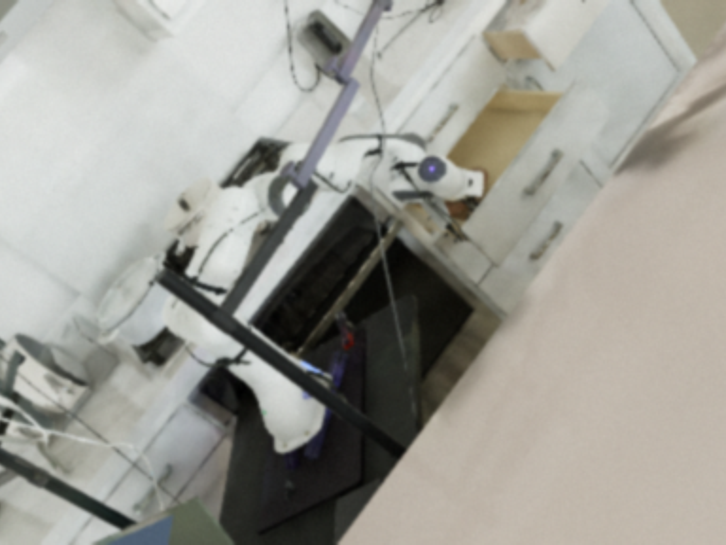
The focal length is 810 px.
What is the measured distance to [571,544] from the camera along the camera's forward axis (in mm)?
1018

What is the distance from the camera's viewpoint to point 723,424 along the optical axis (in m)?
0.97

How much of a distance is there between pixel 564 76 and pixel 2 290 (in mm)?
1862

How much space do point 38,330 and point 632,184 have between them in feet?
6.46

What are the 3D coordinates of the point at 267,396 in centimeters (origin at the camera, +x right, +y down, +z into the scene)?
(-21.8, 28.2, 185.9)

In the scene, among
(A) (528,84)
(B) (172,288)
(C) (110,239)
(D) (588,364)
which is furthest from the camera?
(C) (110,239)

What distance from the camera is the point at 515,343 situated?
1.31 meters

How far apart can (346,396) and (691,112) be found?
968 millimetres

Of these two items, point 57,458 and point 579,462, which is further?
point 57,458

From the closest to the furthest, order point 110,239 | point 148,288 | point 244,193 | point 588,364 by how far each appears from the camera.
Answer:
point 588,364, point 244,193, point 148,288, point 110,239

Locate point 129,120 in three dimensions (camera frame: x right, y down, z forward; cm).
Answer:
(-73.1, -47.7, 256.2)

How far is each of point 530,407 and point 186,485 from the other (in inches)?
52.71

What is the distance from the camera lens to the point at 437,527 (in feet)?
3.91

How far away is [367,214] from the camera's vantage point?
7.551 feet

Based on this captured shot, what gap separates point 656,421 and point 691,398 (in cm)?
5.2

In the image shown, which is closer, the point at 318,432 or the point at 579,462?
the point at 579,462

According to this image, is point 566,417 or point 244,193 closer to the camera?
point 566,417

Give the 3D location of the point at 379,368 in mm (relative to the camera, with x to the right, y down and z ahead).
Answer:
(38, 222, 1893)

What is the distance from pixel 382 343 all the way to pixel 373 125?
64.8 cm

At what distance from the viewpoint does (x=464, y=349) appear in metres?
2.56

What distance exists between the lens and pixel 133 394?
2.25 meters

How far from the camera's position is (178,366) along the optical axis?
2163mm

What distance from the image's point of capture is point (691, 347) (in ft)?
3.52
